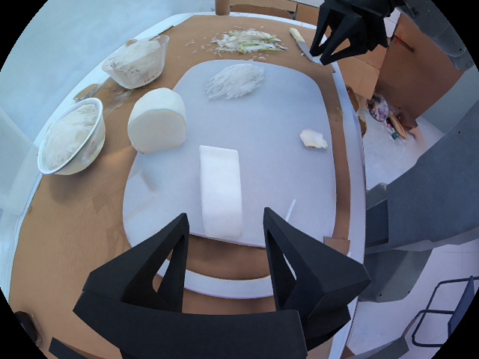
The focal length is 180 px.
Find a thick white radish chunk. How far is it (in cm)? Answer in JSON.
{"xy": [223, 186], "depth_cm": 9.9}
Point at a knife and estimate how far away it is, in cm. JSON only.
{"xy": [296, 35], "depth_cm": 33.1}
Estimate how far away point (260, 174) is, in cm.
16.5
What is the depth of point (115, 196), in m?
0.157
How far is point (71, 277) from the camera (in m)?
0.113
